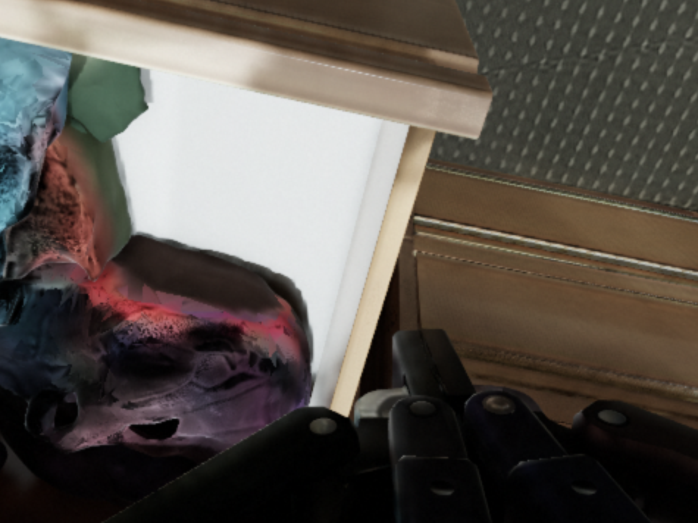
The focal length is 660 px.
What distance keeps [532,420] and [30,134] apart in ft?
1.129

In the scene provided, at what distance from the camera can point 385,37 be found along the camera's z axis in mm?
278

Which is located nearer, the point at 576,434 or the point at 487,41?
the point at 576,434

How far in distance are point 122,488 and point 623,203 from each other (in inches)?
34.30

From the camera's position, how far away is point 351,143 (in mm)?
455

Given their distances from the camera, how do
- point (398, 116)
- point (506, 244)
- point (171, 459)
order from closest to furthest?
1. point (398, 116)
2. point (171, 459)
3. point (506, 244)

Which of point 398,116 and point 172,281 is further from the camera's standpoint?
point 172,281

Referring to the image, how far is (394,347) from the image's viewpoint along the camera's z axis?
0.160 metres

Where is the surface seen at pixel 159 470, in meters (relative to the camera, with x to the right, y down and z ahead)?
(-0.145, 0.160, 0.502)

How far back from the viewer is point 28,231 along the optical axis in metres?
0.406

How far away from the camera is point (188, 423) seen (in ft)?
1.435

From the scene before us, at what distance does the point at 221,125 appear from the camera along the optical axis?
452mm

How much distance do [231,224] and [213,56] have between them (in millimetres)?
261

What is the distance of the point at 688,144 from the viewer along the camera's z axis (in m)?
1.033

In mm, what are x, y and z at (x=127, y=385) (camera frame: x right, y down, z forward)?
(-139, 78, 411)

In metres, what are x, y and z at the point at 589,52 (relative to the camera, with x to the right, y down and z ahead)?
(0.342, -0.298, 0.962)

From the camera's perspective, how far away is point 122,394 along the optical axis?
409mm

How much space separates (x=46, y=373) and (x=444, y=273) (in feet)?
1.582

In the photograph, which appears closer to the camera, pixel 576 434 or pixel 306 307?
pixel 576 434

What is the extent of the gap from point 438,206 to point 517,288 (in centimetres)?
19.0

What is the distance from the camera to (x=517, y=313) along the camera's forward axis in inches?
30.09

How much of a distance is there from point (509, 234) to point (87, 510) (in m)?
0.618

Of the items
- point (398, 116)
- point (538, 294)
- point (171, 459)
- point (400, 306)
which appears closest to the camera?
point (398, 116)
